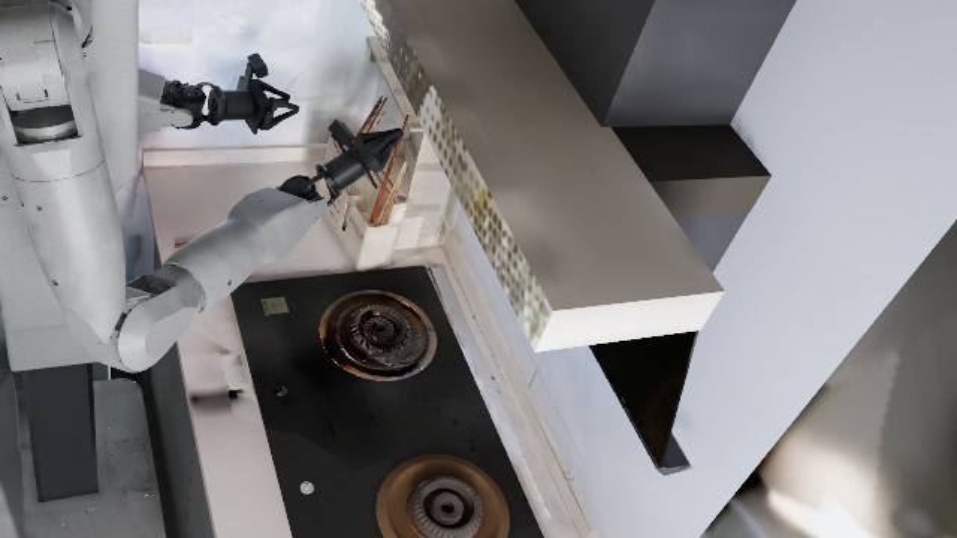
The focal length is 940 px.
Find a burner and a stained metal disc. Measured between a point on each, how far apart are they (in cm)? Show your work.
Burner: at (474, 499), depth ≈ 156.0 cm
Stained metal disc: at (340, 314), depth ≈ 180.9 cm
Offset in the image plane ≈ 39.4 cm
Depth offset = 180.9 − 156.0 = 24.9 cm
Total distance = √(offset in the image plane² + depth offset²) = √(39.4² + 24.9²) = 46.6 cm
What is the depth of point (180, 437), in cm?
201.3
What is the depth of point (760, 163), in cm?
114.8
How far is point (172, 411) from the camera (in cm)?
210.2
